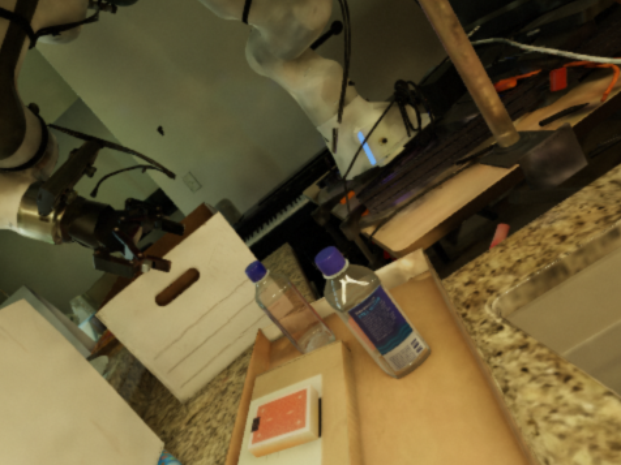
State how much farther from the camera the point at (180, 279) is than the water bottle @ (393, 340).
around 0.216 m
Give the 3D distance separating the water bottle @ (393, 340) and the point at (564, 323).
around 0.244 m
Please determine how far apart the point at (193, 81) and the clear bottle @ (311, 324) are.
around 1.923 m
Is the separation between the clear bottle @ (311, 324) and the camera under 0.8 m? True or false?
true
Tell me the distance between the white paper bag @ (0, 446) and the point at (180, 279).
around 0.362 m
